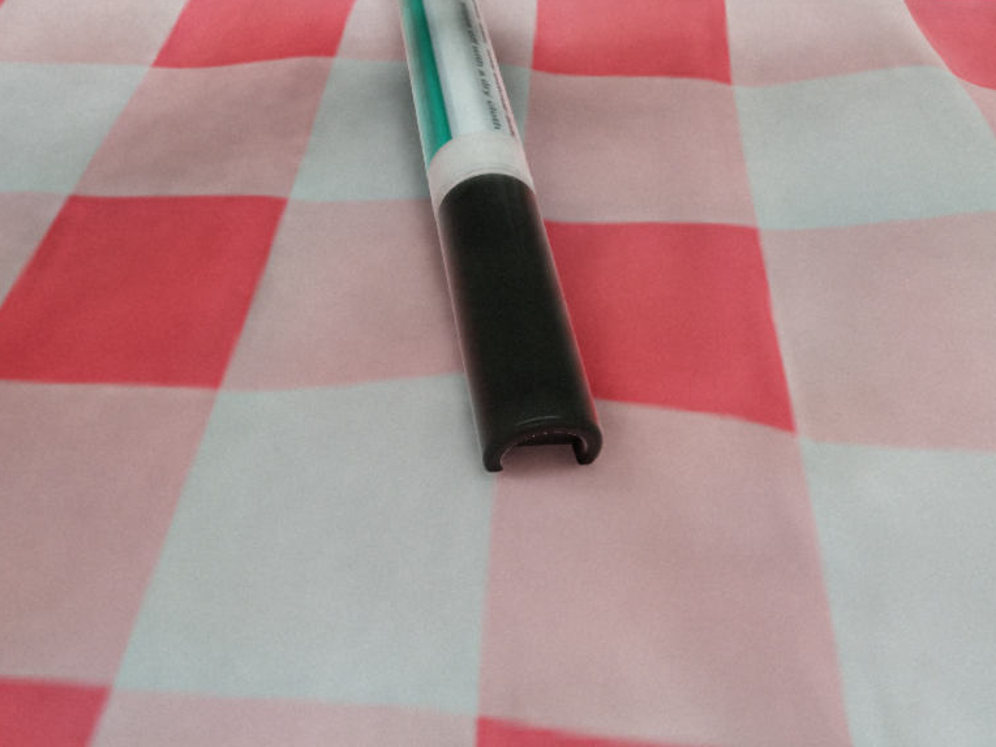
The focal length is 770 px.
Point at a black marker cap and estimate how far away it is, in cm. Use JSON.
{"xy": [503, 291], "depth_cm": 9.9}
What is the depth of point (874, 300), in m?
0.117
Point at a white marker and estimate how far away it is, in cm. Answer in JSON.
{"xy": [468, 72], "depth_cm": 12.8}
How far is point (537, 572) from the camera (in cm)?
8.7
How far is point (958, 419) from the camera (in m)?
0.105
